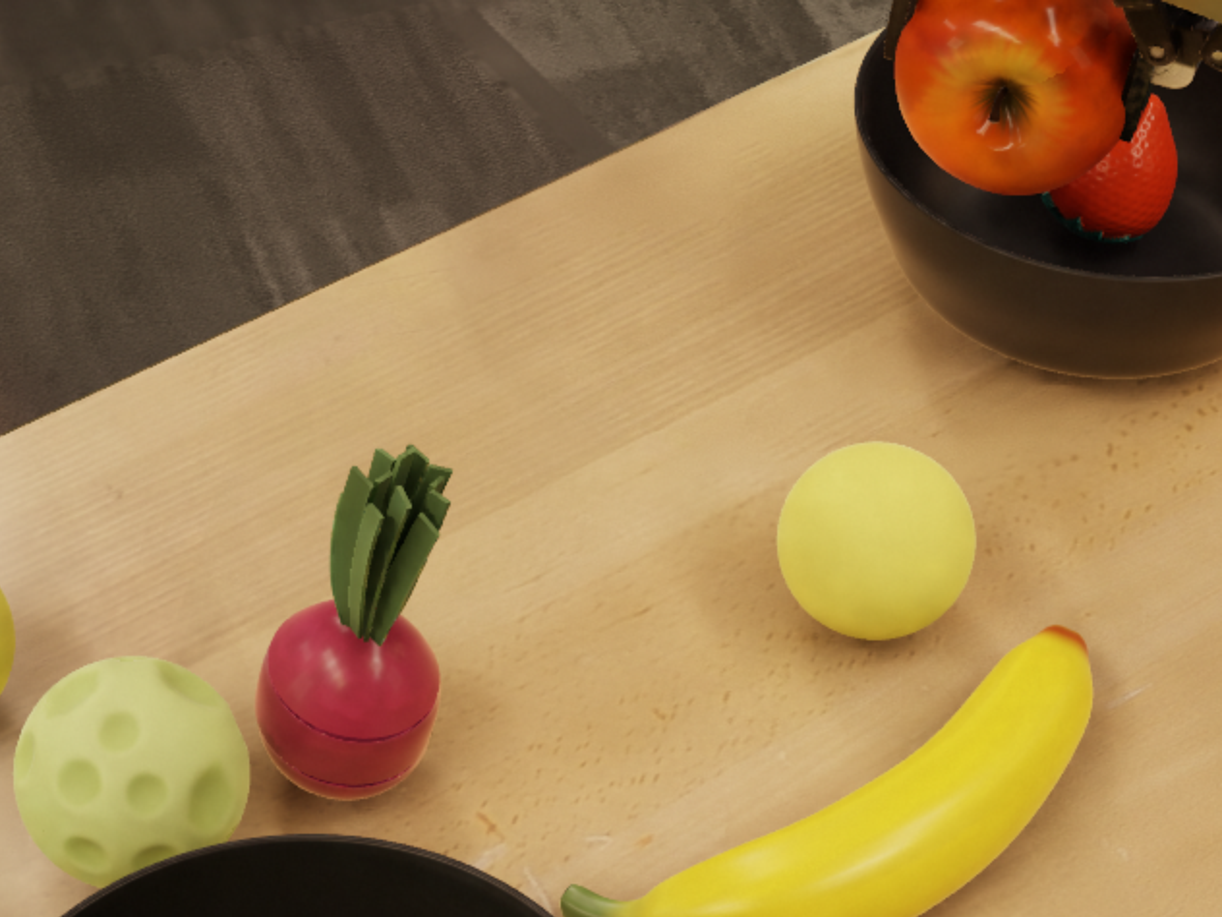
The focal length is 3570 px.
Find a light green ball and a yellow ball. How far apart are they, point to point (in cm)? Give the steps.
Light green ball: at (130, 722), depth ≈ 96.0 cm
Yellow ball: at (871, 556), depth ≈ 103.6 cm
Offset across the image ≈ 21.1 cm
Depth offset = 103.6 − 96.0 = 7.6 cm
Total distance = √(offset across the image² + depth offset²) = √(21.1² + 7.6²) = 22.4 cm
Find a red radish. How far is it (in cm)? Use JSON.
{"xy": [387, 527], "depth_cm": 95.0}
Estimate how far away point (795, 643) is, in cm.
107.4
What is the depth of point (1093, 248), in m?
1.209
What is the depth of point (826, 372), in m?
1.164
